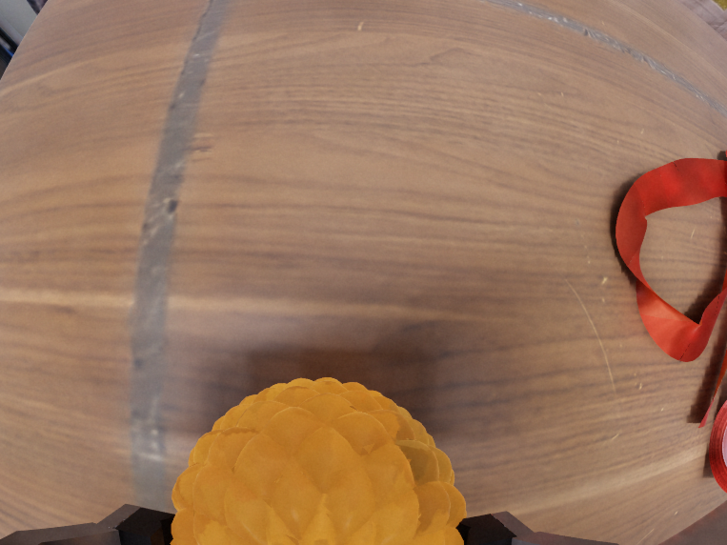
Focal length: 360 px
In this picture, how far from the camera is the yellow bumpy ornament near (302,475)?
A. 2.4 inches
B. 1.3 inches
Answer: A.
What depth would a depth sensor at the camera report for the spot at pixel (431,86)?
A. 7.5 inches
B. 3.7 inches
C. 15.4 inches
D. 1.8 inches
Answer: A.
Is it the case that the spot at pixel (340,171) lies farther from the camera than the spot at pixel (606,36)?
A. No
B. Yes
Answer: A.
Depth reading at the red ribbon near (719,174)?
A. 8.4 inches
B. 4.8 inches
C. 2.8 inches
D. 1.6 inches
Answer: A.
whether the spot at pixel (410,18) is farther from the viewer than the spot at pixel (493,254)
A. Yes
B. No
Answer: A.
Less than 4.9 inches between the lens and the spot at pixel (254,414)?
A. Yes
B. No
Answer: A.
